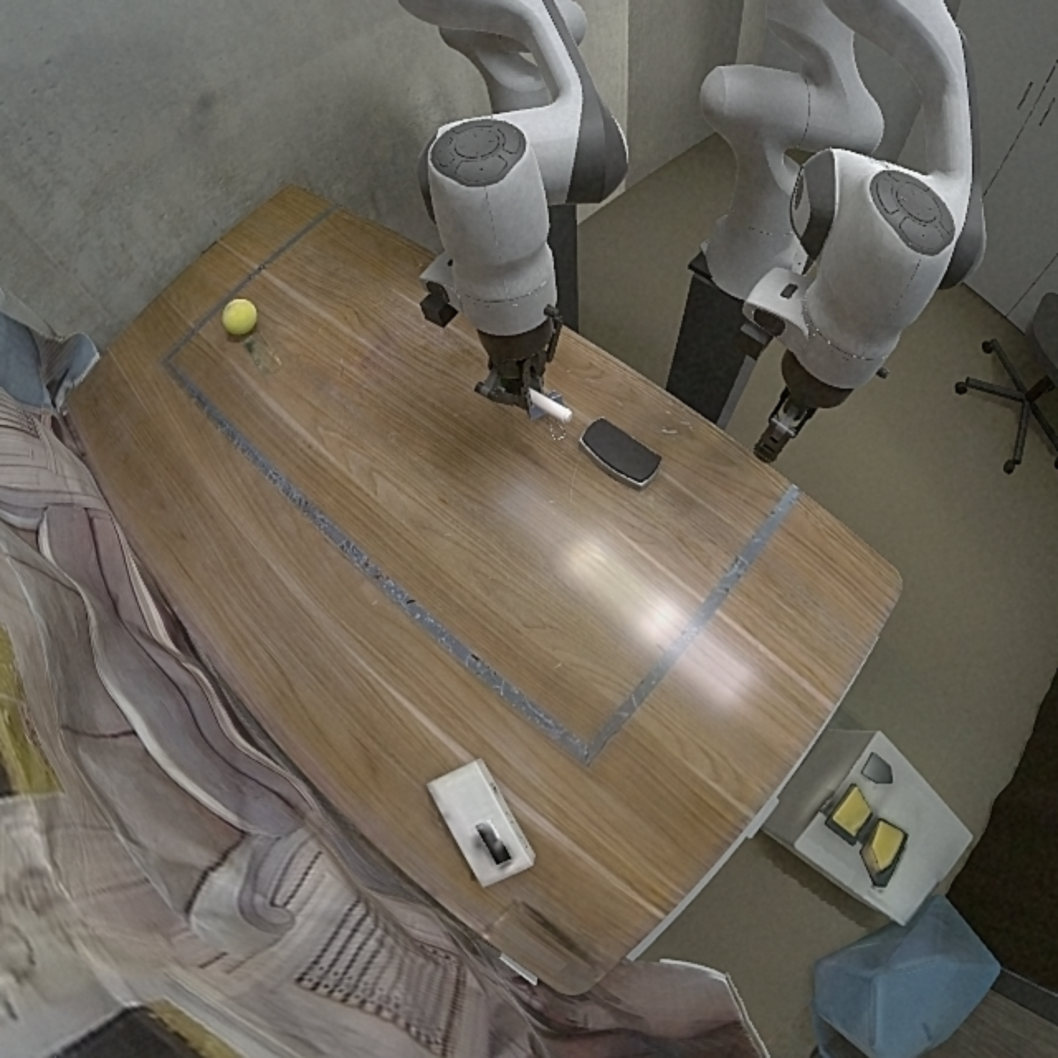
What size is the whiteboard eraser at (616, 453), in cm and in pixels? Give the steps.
Actual size ≈ 11.4 cm
Opposite edges: (583, 431), (654, 479)
Apparent size = √((654 - 583)² + (479 - 431)²) = 86 px
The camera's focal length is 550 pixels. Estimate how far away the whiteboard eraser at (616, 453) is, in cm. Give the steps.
Depth = focal length · actual size / apparent size = 550 · 11.4 / 86 = 72.9 cm
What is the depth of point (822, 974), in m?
1.042
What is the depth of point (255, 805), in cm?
51.0
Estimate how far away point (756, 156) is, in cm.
56.1
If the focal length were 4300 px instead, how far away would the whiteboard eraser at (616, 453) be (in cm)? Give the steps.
Depth = focal length · actual size / apparent size = 4300 · 11.4 / 86 = 570.0 cm
